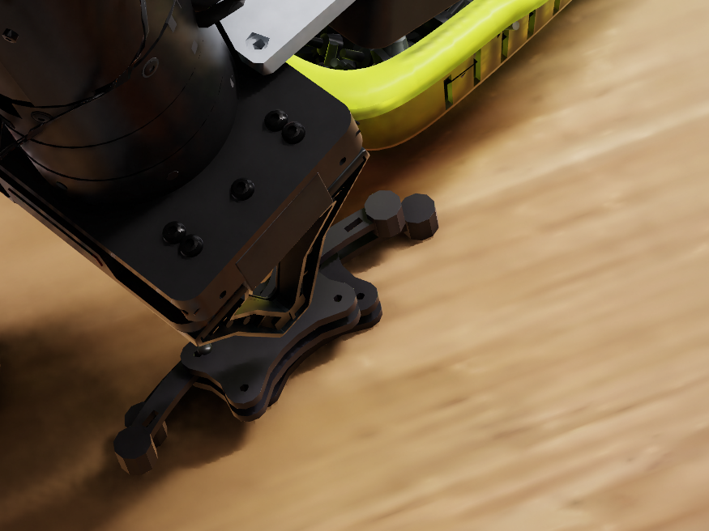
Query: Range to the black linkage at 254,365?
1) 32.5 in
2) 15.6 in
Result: 1
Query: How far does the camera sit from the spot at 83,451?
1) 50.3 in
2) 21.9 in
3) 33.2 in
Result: 3
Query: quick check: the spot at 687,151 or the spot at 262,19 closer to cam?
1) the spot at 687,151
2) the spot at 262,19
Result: 2
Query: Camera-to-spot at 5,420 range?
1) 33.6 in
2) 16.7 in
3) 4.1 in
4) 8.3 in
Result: 1
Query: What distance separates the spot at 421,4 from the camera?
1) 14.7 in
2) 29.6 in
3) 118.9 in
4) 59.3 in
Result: 2
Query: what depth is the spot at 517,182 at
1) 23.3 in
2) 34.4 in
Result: 2
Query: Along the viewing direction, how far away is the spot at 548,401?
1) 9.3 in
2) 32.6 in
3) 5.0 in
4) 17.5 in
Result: 2
